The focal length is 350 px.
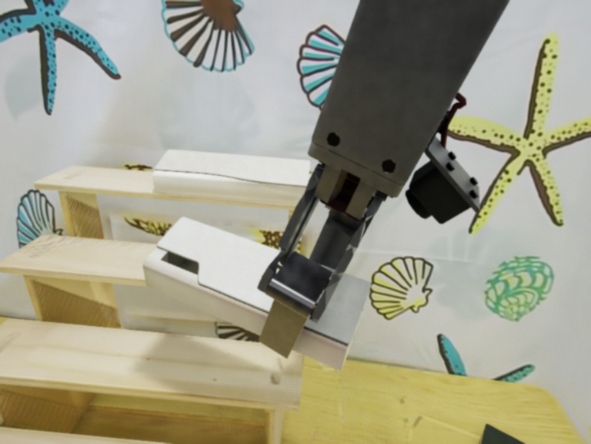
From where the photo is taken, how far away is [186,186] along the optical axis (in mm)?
359

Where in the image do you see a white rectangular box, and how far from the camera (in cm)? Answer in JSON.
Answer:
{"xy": [208, 179], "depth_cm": 35.4}

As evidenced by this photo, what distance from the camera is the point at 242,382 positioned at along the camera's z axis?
0.302 metres

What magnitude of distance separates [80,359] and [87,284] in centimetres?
14.2

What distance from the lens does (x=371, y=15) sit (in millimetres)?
110

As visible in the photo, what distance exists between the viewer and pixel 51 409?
0.385 metres

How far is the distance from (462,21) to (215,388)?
0.300 metres

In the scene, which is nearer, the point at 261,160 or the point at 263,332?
the point at 263,332

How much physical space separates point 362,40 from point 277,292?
10.4 cm

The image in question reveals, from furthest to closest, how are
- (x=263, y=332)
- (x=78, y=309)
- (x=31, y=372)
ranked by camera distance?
(x=78, y=309) > (x=31, y=372) > (x=263, y=332)

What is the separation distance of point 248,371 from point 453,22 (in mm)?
298

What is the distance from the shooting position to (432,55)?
108mm

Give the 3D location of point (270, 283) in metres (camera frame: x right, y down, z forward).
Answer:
(-0.011, 0.027, 0.157)

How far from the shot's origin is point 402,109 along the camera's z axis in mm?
119

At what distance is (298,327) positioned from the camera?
194 millimetres

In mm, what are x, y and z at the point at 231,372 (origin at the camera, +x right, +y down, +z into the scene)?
(-57, 133, 311)

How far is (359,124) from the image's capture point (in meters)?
0.127

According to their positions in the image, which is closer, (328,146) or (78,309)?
(328,146)
